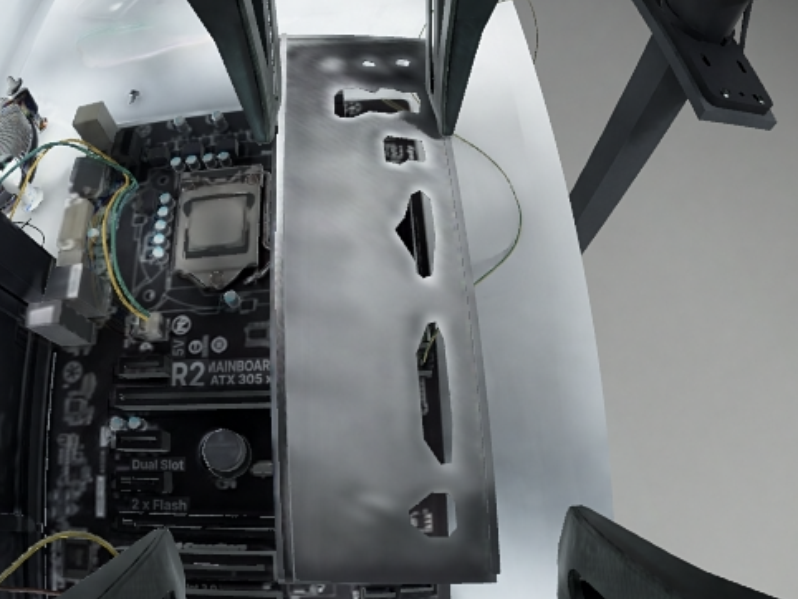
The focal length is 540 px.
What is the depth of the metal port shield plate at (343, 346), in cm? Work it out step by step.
True size: about 5.0 cm
Edges: (270, 312), (476, 305)
Size in the image = sqrt((476 - 270)^2 + (312 - 305)^2) = 206 px
Depth = focal length * true size / size in the image = 540 * 5.0 / 206 = 13.1 cm
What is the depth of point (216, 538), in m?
0.24
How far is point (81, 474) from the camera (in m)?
0.25
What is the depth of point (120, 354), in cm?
26.7
